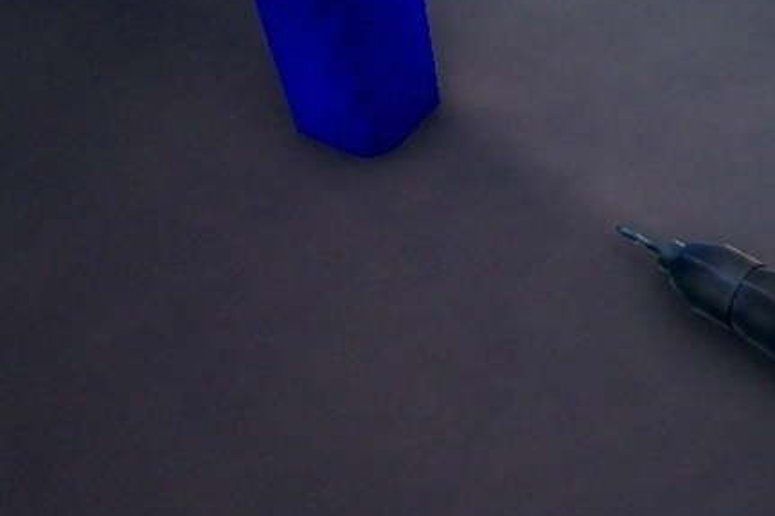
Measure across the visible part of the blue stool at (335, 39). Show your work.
True span ≈ 6.7 cm
Edges: (269, 49), (429, 26)
Span in pixels = sqrt((429 - 269)^2 + (49 - 26)^2) = 162 px
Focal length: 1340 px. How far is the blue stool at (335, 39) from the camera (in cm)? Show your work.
Depth = focal length * true span / span in pixels = 1340 * 6.7 / 162 = 55.4 cm
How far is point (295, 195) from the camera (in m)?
0.559
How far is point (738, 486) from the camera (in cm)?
46.0
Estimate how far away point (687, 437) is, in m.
0.473
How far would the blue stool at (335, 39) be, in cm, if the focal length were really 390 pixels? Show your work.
Depth = focal length * true span / span in pixels = 390 * 6.7 / 162 = 16.1 cm
